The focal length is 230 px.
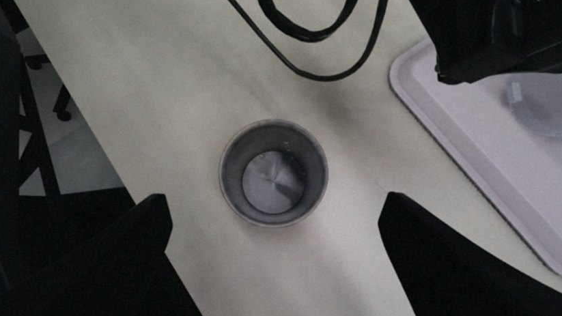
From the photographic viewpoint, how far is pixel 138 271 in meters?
0.08

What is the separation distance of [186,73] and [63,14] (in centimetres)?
16.8

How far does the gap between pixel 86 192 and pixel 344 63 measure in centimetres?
54.5

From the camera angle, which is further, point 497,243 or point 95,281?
point 497,243

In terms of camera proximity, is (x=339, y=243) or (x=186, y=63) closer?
(x=339, y=243)

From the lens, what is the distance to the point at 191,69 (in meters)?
0.24

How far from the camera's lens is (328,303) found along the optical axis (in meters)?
0.20

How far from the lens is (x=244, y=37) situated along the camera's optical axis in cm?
25.4

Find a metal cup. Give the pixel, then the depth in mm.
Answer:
(260, 182), 215 mm

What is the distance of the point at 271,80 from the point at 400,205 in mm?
191

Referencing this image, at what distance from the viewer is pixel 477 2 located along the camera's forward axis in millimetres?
98

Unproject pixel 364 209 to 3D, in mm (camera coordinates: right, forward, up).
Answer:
(79, 221, -49)

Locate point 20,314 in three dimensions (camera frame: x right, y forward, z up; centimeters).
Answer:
(-5.5, 4.6, -3.3)

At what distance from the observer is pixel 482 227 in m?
0.22

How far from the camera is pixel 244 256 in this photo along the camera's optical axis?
209 mm

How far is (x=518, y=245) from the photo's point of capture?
0.22m

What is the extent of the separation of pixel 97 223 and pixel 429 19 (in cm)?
58.7

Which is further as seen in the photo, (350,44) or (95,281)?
(350,44)
